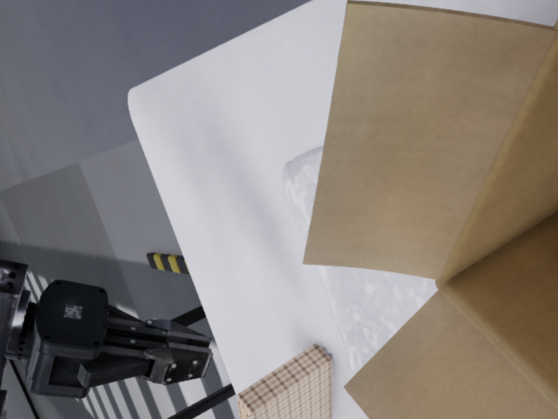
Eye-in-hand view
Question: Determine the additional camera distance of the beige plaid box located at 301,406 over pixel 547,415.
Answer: 38.2cm

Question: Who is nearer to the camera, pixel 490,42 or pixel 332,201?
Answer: Pixel 490,42

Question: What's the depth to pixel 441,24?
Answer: 19.6cm

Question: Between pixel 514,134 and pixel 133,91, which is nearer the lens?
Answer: Pixel 514,134

